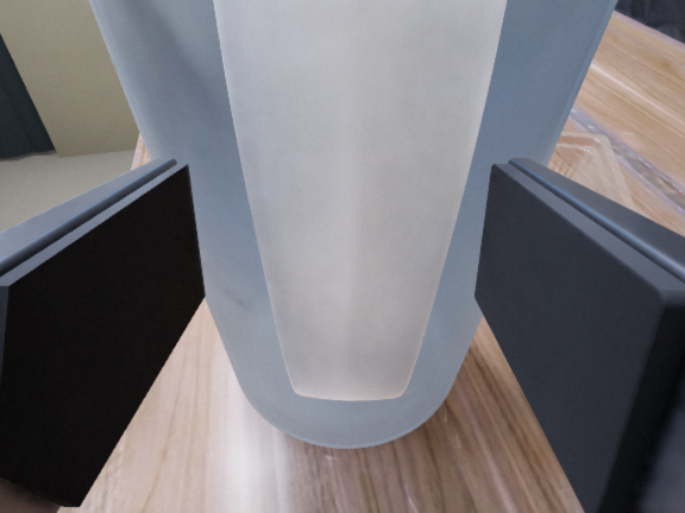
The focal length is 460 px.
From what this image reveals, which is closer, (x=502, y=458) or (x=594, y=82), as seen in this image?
(x=502, y=458)

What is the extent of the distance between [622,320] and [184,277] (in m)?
0.069

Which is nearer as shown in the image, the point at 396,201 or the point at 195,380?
the point at 396,201

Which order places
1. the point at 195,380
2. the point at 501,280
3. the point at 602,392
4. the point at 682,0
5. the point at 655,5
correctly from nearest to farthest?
the point at 602,392 < the point at 501,280 < the point at 195,380 < the point at 682,0 < the point at 655,5

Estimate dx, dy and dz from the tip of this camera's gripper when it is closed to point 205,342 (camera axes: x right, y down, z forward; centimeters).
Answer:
(-8.6, 5.9, 19.9)

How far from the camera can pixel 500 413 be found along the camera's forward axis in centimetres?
25.8

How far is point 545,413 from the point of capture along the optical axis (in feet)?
0.204

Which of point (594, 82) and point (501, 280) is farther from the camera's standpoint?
point (594, 82)

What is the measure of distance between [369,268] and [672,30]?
33.32 inches

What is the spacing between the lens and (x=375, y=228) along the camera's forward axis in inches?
2.55

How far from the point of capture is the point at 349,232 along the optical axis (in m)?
0.065

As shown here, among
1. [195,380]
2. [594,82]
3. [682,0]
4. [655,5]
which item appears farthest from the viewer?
[655,5]

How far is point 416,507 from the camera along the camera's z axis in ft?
0.730

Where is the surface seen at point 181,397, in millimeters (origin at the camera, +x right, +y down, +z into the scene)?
(-92, 80, 263)

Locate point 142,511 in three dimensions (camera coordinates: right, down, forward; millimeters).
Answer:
(-96, 122, 220)

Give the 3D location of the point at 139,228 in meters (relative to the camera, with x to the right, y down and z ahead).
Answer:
(-0.029, -0.004, 0.066)

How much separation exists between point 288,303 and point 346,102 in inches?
1.53

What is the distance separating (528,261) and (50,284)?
61mm

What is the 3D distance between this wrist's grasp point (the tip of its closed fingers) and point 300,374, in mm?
32

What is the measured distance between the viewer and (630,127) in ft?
1.615

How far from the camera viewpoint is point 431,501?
0.225 meters

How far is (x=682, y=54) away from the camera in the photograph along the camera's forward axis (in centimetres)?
64.1

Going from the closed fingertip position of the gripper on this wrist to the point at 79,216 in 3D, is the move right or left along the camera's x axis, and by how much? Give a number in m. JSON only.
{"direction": "left", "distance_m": 0.032}

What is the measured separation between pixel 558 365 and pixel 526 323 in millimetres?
11

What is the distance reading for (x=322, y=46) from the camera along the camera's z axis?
4.8cm

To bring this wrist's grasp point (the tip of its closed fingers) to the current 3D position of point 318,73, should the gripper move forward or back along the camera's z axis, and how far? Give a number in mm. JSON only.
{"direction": "back", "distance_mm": 42}

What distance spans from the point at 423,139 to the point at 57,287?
0.142 ft
